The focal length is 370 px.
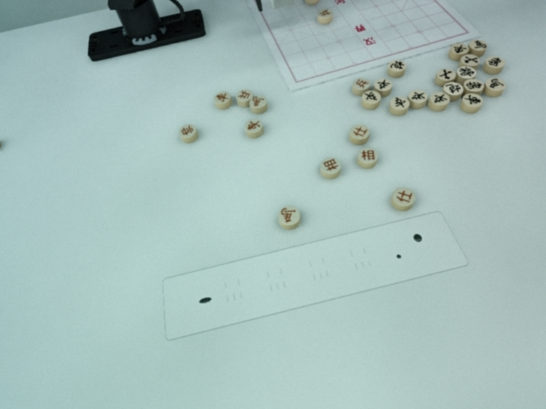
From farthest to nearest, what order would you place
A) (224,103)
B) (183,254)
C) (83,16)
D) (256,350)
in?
(83,16), (224,103), (183,254), (256,350)

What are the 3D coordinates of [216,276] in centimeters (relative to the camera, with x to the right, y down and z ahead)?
(-6.0, 7.7, 39.7)

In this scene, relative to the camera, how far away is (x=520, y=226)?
0.392 metres

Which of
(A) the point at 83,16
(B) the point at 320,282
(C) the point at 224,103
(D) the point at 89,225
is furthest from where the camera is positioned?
(A) the point at 83,16

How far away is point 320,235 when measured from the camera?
1.349 feet

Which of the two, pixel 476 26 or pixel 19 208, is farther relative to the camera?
pixel 476 26

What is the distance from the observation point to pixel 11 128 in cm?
55.9

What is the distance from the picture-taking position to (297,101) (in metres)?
0.525

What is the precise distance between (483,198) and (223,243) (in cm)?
29.5

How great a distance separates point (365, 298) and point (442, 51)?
398 mm

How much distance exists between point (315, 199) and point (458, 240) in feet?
0.521

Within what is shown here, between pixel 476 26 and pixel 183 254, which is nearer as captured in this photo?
pixel 183 254

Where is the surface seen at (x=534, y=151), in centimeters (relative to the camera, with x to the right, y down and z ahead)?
(30.9, -6.2, 43.9)

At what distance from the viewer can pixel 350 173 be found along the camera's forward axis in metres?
0.451

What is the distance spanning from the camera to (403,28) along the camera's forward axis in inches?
22.90

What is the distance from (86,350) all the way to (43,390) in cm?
4.9

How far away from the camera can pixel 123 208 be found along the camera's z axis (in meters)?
0.459

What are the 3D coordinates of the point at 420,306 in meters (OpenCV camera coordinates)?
(0.142, 0.099, 0.360)

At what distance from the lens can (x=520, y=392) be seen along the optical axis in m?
0.314

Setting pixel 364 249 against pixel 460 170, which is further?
pixel 460 170

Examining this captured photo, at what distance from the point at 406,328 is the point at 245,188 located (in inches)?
9.27

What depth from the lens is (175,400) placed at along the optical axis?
33.9 cm

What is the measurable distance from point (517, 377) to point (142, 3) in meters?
0.667
